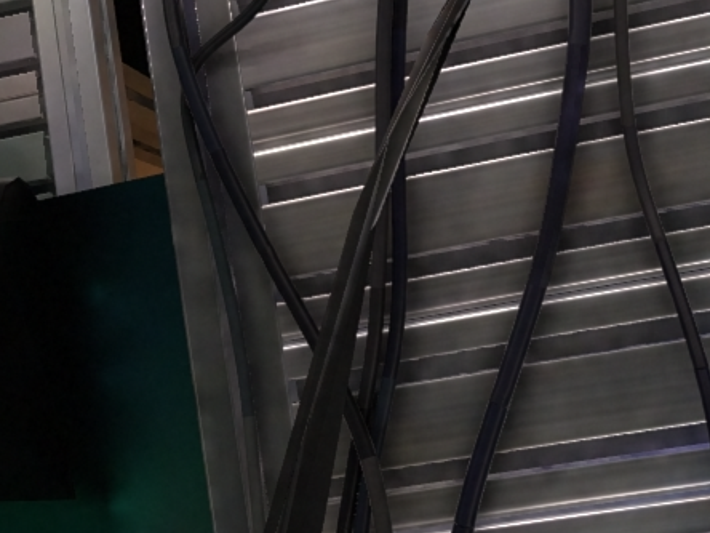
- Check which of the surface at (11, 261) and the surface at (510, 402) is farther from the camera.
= surface at (11, 261)
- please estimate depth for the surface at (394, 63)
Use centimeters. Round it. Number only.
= 35
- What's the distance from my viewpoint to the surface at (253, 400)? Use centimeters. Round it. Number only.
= 37
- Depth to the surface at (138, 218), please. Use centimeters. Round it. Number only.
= 43
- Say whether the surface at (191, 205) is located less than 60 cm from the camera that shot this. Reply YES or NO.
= YES
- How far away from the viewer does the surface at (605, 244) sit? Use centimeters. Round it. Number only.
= 34
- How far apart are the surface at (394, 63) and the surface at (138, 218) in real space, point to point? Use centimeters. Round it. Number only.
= 15
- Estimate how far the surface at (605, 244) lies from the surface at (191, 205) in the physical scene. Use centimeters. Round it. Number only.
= 17
